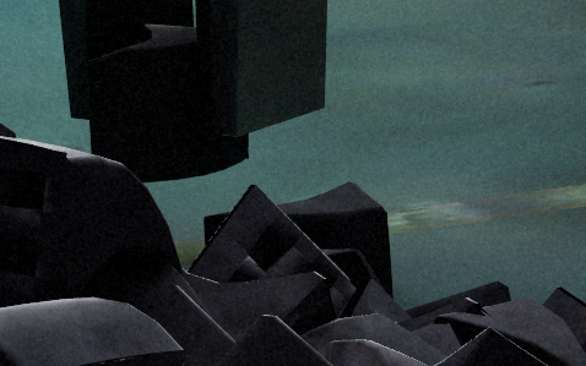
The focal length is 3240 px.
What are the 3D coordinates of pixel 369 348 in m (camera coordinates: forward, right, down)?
(0.339, 0.008, 0.017)

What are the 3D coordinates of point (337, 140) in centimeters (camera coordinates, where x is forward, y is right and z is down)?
(58.1, 0.8, -0.8)

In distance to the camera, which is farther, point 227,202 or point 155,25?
point 227,202

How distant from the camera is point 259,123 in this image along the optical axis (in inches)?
19.19

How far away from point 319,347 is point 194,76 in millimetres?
144

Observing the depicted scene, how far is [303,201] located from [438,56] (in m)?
0.21

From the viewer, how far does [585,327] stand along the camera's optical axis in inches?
14.59

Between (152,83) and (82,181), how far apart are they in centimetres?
15.1

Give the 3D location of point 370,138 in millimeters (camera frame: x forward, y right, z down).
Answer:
(581, 14, -8)

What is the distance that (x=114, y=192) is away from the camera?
0.34 meters

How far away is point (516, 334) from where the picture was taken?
366 mm

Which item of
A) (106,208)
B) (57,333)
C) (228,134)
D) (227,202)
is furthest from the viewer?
(227,202)

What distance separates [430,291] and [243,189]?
0.247 ft

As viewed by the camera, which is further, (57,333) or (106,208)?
(106,208)

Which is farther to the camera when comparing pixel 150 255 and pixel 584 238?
pixel 584 238

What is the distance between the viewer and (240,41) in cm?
48.0

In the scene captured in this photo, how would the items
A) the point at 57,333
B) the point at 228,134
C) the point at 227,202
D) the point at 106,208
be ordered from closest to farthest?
the point at 57,333
the point at 106,208
the point at 228,134
the point at 227,202

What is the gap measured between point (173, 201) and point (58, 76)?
0.11 m

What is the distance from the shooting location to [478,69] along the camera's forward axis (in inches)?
25.06

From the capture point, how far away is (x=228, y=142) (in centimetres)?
49.3

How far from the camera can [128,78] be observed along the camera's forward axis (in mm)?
483

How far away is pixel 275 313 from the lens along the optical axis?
1.138ft

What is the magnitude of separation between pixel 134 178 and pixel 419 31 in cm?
34.0
